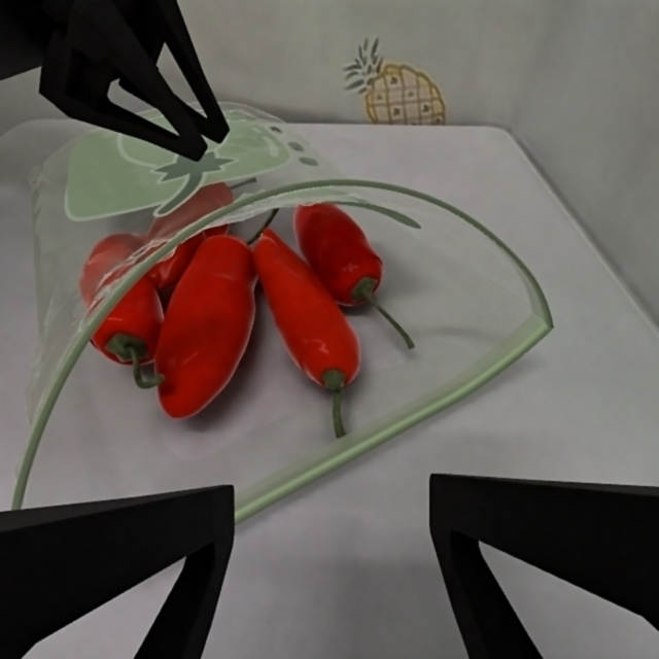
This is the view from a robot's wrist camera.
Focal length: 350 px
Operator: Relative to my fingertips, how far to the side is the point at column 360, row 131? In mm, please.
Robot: Right by 38 millimetres.
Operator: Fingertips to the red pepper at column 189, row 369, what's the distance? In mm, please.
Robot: 99 millimetres.
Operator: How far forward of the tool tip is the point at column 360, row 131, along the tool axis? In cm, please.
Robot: 34.5 centimetres.
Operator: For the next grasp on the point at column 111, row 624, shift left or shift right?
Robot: Left.
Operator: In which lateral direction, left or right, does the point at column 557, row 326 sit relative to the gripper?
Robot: Right.
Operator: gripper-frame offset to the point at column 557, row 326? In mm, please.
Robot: Right by 149 millimetres, then up by 43 millimetres, then forward by 145 millimetres.
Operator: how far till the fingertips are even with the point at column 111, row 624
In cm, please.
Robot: 4.6 centimetres.
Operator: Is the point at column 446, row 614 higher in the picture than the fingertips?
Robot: No.
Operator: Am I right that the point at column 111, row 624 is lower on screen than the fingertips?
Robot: Yes.
